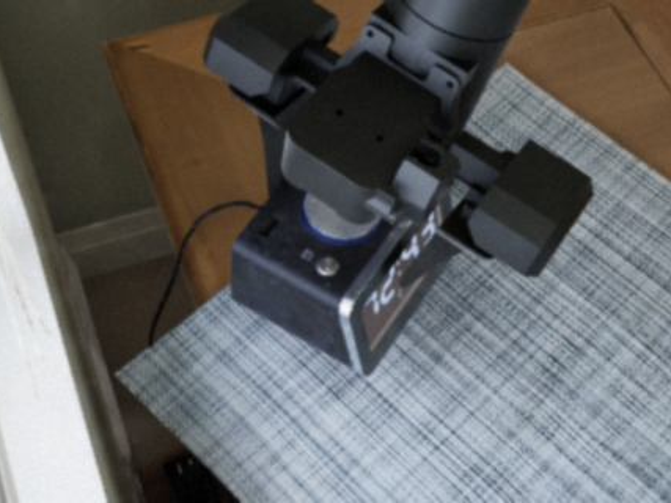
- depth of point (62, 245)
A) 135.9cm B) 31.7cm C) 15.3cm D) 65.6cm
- A
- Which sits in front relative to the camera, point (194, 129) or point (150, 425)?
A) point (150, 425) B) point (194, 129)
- B
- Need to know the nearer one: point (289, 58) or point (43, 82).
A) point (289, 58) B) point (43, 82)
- A
